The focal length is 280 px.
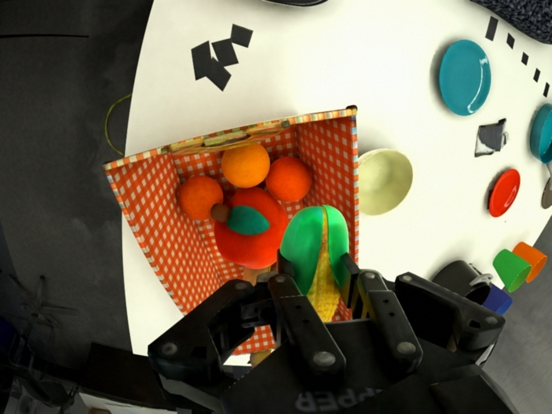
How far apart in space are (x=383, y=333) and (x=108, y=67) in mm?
1137

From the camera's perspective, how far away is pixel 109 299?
4.563ft

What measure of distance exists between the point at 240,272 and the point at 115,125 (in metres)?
0.91

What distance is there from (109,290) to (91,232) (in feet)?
1.37

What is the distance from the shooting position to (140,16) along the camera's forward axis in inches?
29.26

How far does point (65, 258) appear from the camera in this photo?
1196 millimetres

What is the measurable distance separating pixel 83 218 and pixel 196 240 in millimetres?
1153

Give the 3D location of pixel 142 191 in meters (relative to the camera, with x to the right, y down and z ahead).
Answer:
(-0.109, -0.013, 0.209)

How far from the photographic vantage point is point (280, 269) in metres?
0.14

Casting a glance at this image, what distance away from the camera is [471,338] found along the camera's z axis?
7.5cm

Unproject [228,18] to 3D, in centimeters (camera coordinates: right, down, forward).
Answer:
(-4.4, -17.2, 21.0)

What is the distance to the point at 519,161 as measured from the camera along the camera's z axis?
1.167ft

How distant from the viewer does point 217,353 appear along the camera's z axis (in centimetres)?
7.6

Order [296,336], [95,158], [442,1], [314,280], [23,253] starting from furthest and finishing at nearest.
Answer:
[23,253] > [95,158] > [442,1] > [314,280] > [296,336]

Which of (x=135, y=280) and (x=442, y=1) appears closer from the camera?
(x=442, y=1)

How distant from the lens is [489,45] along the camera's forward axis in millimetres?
246

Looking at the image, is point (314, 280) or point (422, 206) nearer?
point (314, 280)
